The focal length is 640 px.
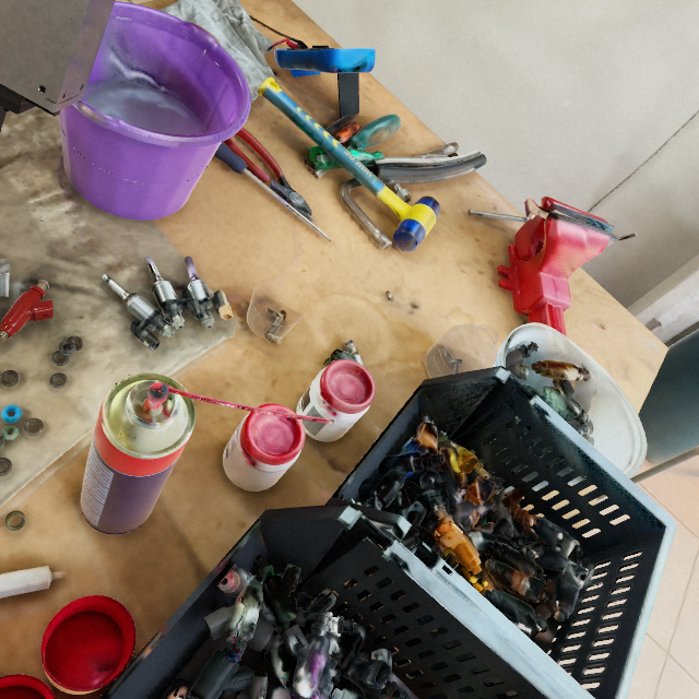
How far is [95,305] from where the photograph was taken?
1.852ft

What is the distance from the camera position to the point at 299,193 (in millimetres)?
744

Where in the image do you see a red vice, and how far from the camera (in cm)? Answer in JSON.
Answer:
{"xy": [536, 245], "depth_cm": 81.2}

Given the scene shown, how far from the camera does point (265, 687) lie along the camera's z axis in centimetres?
42.1

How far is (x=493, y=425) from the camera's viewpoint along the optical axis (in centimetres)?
57.4

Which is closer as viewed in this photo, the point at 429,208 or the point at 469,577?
the point at 469,577

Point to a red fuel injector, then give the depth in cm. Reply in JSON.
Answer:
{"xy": [22, 309], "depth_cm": 51.6}

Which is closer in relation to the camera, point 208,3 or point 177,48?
point 177,48

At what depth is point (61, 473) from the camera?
0.483 m

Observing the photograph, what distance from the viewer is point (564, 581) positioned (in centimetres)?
54.6

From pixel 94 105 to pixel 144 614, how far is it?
0.454 metres

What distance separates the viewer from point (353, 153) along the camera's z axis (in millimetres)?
783

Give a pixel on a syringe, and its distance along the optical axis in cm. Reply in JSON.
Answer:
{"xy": [13, 584], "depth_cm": 42.0}

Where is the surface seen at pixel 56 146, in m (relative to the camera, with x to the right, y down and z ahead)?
(-0.293, -0.203, 0.636)

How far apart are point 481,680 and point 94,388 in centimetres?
37.0

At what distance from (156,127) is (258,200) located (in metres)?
0.135

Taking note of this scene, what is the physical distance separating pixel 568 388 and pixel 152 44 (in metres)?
0.526

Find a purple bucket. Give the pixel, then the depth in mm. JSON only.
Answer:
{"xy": [139, 90], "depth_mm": 637}

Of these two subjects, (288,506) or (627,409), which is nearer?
(288,506)

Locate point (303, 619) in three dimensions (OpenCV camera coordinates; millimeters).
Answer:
(-33, 194, 455)

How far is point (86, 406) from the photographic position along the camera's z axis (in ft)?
1.691

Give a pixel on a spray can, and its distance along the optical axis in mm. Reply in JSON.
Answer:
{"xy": [125, 480], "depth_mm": 383}

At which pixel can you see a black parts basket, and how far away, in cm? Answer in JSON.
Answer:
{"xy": [461, 413], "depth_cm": 58.3}
